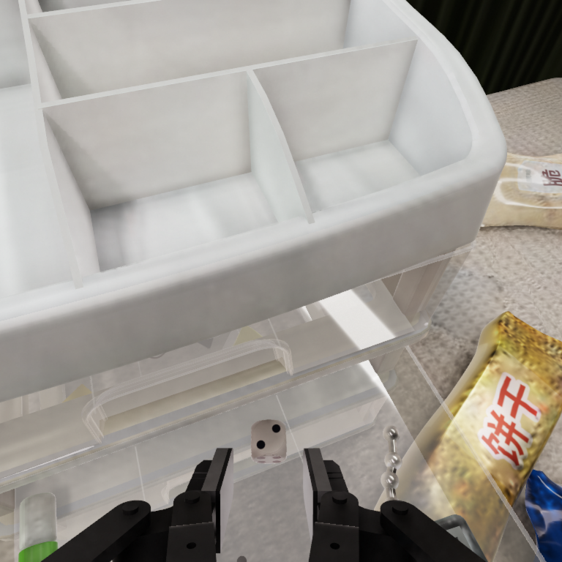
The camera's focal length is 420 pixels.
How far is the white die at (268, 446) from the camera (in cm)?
21.0
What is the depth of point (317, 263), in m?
0.12
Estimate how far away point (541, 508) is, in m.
0.23
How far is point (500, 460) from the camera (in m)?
0.23
